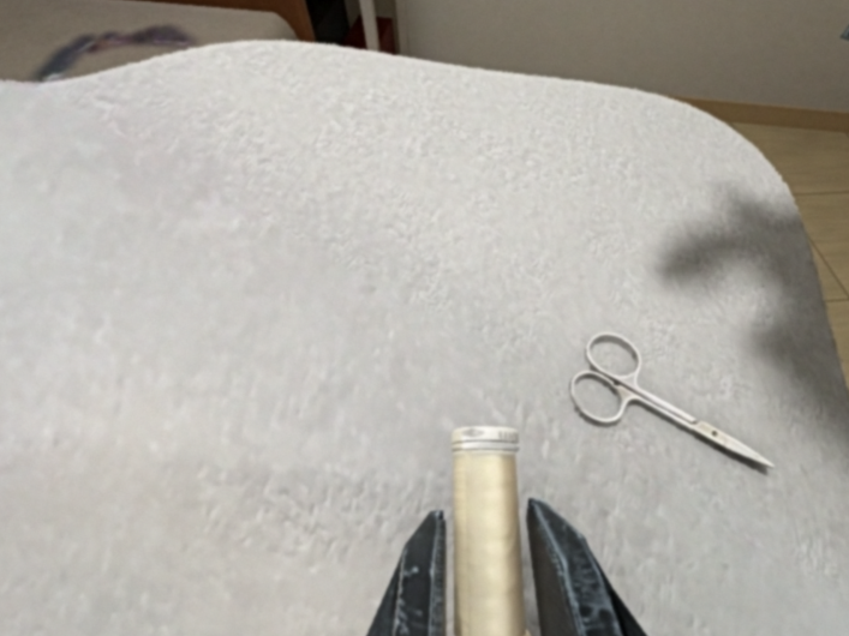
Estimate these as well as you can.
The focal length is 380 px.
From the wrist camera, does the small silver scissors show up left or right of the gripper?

Right.

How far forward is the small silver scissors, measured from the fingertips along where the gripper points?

Approx. 5.0 cm.

